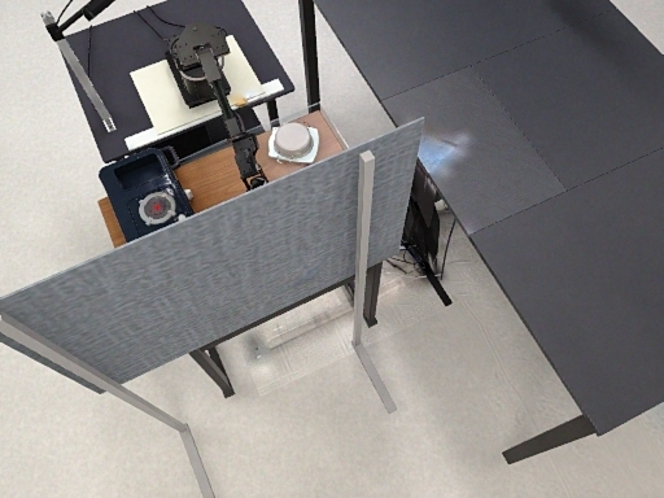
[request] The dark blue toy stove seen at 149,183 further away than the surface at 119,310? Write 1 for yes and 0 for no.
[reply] 1
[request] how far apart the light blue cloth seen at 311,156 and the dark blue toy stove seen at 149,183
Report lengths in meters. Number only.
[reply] 0.39
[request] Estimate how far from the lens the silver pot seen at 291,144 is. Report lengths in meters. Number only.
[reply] 1.38
